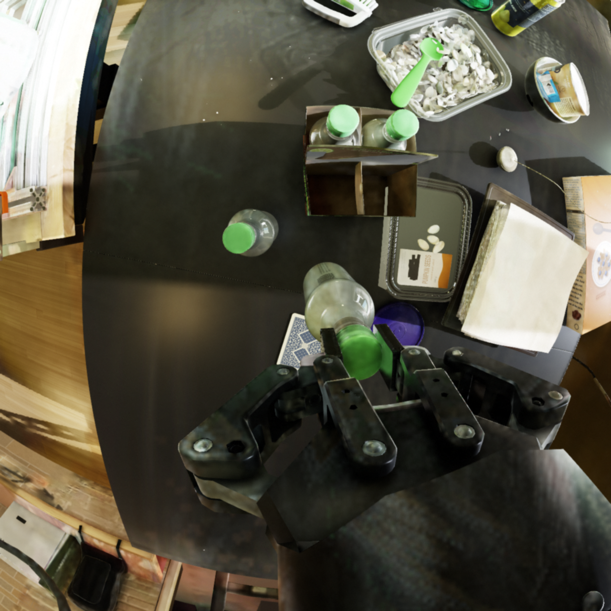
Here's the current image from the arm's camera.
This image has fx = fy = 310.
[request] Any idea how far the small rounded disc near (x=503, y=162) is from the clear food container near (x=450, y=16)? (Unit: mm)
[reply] 229 millimeters.
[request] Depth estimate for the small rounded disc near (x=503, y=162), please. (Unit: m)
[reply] 0.349 meters.
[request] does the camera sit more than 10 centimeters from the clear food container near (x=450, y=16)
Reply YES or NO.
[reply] YES.
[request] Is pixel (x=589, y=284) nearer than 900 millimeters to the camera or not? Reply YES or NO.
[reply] YES.
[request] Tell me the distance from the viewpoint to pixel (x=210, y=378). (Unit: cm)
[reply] 46.4 centimeters.
